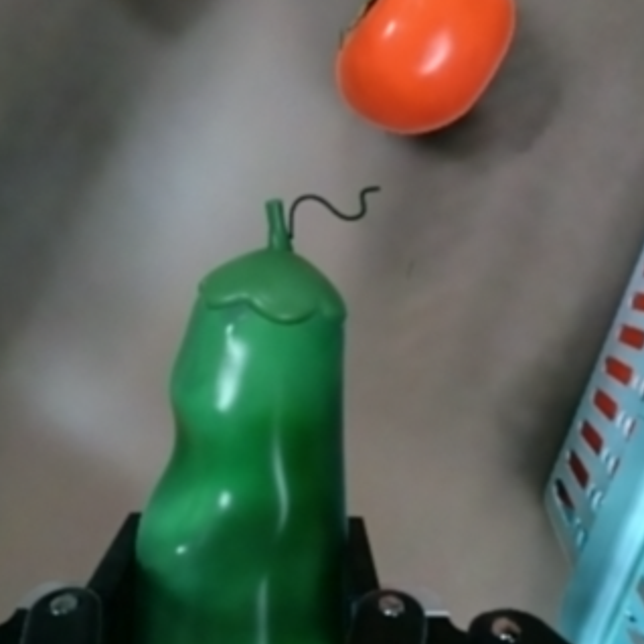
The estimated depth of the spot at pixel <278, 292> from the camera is 4.8in.
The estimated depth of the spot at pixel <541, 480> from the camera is 13.3in.
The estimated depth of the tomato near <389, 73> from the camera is 9.7in.
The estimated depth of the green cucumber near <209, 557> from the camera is 4.7in.
